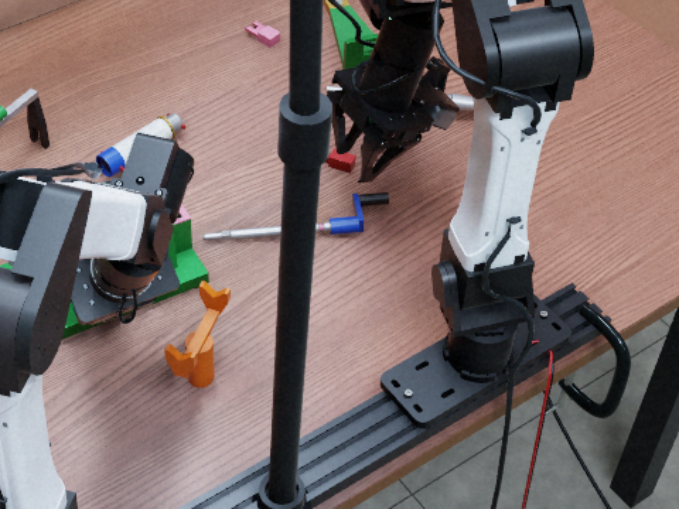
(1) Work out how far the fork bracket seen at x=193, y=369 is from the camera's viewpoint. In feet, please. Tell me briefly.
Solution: It's about 4.3ft away.
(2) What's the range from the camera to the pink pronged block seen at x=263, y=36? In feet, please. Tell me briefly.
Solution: 5.5ft, roughly.
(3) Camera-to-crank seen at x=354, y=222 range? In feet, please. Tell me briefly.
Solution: Its depth is about 4.8ft.
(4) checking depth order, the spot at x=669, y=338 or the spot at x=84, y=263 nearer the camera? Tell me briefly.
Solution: The spot at x=84, y=263 is closer.
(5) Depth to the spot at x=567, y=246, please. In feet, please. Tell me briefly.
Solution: I'd estimate 4.8ft.
